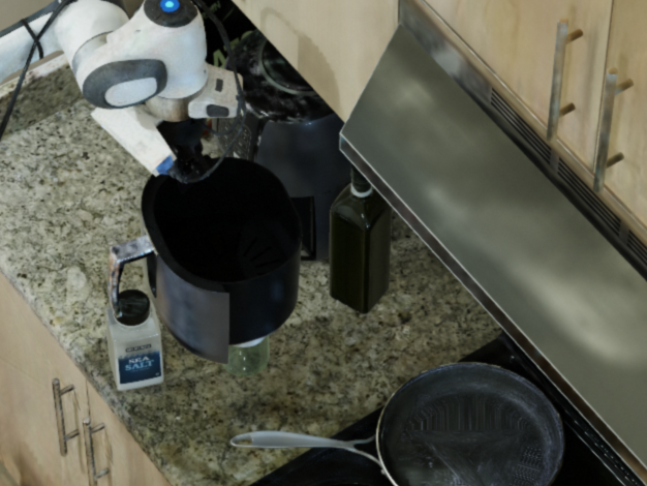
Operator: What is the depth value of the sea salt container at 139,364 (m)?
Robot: 4.47 meters
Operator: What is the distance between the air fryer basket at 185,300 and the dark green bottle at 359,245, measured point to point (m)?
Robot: 0.50 meters
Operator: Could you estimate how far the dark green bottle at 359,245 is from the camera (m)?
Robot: 4.48 meters
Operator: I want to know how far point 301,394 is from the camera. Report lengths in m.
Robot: 4.52 meters
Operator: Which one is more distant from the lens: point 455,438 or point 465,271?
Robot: point 455,438
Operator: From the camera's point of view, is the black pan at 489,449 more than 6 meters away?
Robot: no
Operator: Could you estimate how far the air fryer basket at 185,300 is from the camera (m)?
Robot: 4.04 meters
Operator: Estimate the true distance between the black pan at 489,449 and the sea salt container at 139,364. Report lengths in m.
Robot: 0.54 meters
